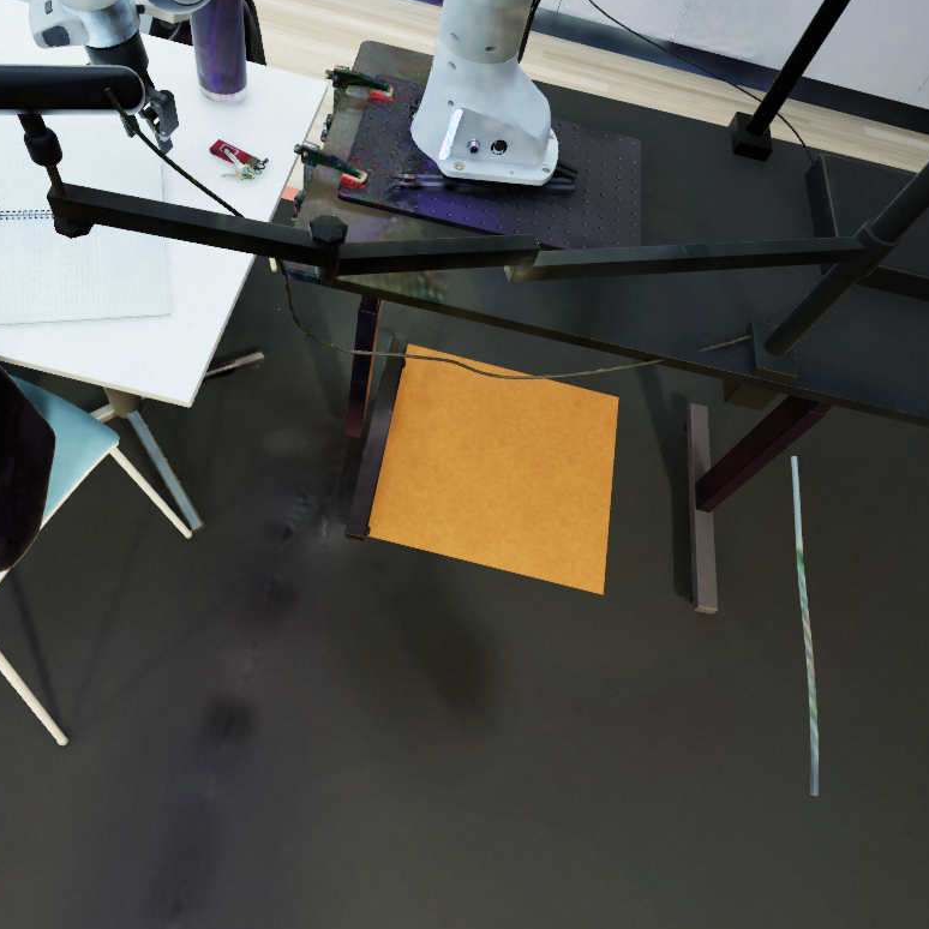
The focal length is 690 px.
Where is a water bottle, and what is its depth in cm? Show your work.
Location: (215, 29)
Opposite edges: (192, 34), (244, 31)
Span in pixels = √((244 − 192)² + (34 − 31)²) = 52 px
Physical span ≈ 8.5 cm
Distance from the camera = focal length × physical span ÷ span in pixels = 690 × 8.5 ÷ 52 = 112.8 cm
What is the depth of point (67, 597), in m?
1.514
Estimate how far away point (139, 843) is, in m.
1.317
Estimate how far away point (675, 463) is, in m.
1.896
